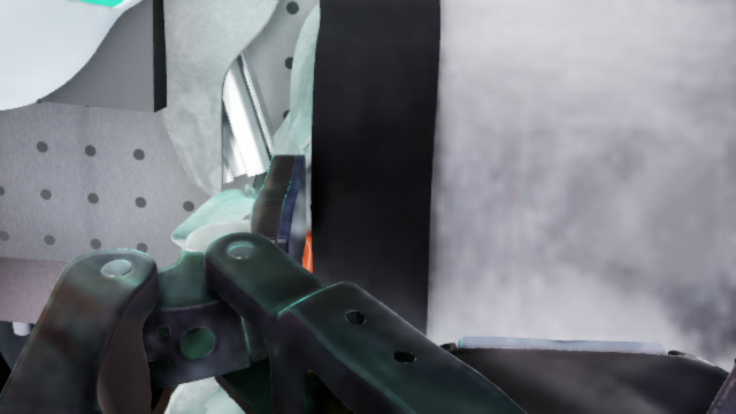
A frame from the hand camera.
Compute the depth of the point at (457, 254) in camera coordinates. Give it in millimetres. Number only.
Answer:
141
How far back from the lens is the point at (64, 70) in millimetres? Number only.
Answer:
288
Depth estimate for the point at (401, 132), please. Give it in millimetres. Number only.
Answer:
139
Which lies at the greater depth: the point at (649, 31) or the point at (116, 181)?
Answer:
point at (116, 181)
